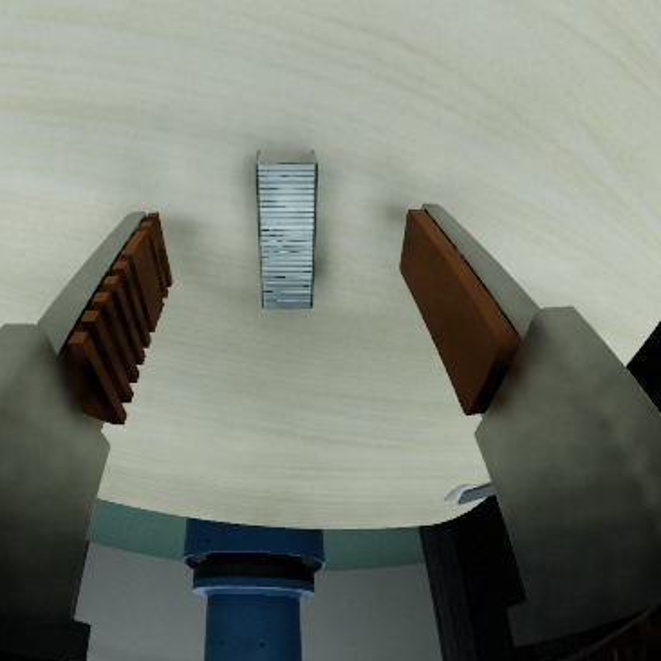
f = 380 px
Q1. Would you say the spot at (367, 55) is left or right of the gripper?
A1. Right

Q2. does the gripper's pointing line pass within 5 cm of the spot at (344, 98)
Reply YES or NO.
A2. YES

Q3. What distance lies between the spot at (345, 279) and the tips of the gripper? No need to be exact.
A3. 3 cm

